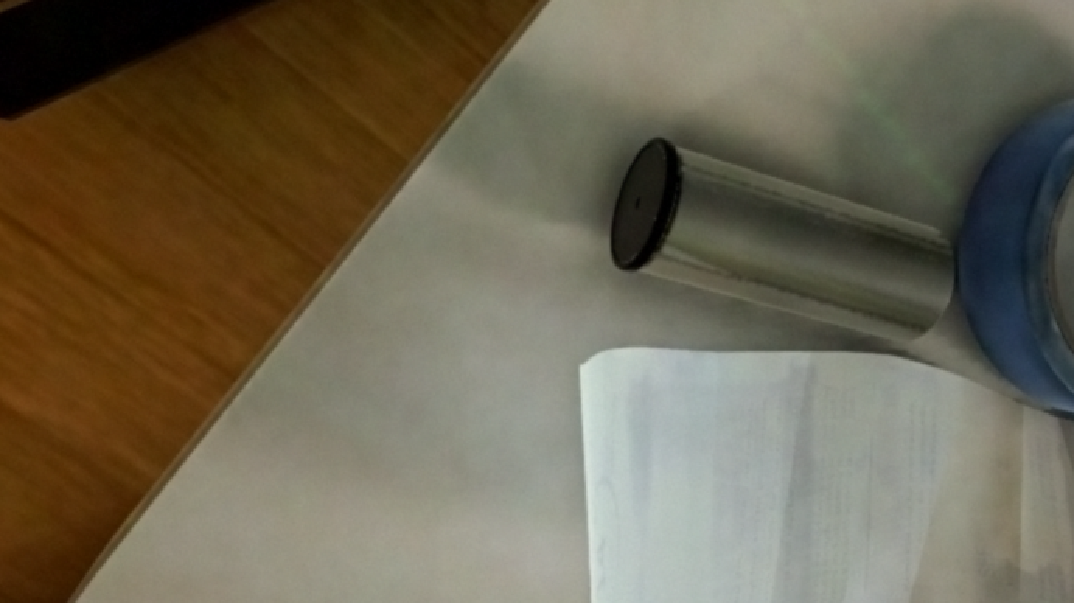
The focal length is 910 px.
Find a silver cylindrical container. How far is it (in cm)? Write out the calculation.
Location: (774, 263)
Endpoints: (617, 195), (946, 305)
Apparent size = √((946 − 617)² + (305 − 195)²) = 347 px
True size ≈ 8.7 cm
Distance from the camera = focal length × true size ÷ apparent size = 910 × 8.7 ÷ 347 = 22.8 cm
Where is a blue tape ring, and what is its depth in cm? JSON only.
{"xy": [1011, 268], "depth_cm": 24.7}
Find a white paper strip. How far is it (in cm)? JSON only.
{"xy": [832, 508], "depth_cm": 23.5}
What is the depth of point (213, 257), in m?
0.877
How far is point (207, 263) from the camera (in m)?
0.875
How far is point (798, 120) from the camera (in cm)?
25.4
